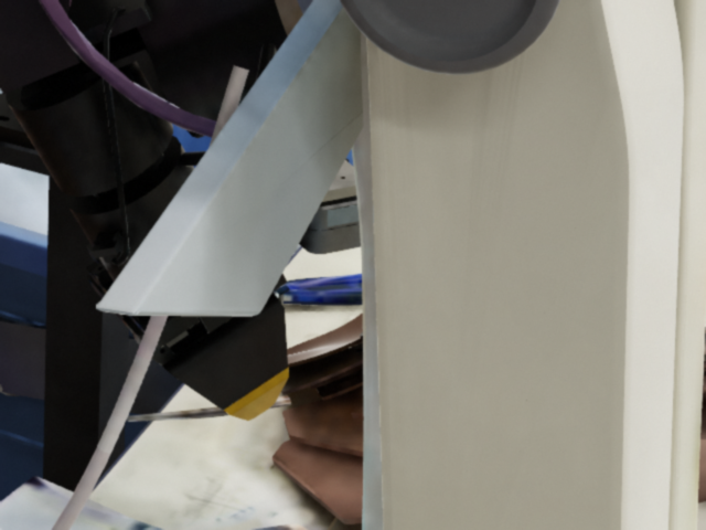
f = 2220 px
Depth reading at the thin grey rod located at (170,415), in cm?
103.6
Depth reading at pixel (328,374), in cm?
108.7
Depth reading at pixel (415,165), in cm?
77.3
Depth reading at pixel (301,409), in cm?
111.6
